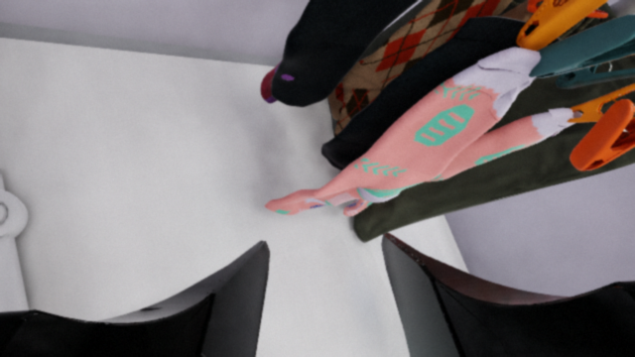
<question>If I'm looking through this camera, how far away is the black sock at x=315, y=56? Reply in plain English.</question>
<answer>The black sock at x=315, y=56 has a depth from the camera of 10.7 inches.</answer>
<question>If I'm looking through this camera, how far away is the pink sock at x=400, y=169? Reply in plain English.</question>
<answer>The pink sock at x=400, y=169 has a depth from the camera of 11.3 inches.</answer>
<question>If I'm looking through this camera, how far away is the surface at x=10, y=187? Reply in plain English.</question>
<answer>The surface at x=10, y=187 has a depth from the camera of 12.5 inches.</answer>
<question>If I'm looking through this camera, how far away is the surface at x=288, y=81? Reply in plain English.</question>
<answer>The surface at x=288, y=81 has a depth from the camera of 13.2 inches.</answer>
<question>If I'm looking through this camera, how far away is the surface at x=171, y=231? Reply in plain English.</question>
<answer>The surface at x=171, y=231 has a depth from the camera of 15.6 inches.</answer>
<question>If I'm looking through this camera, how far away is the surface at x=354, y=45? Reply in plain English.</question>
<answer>The surface at x=354, y=45 has a depth from the camera of 10.7 inches.</answer>
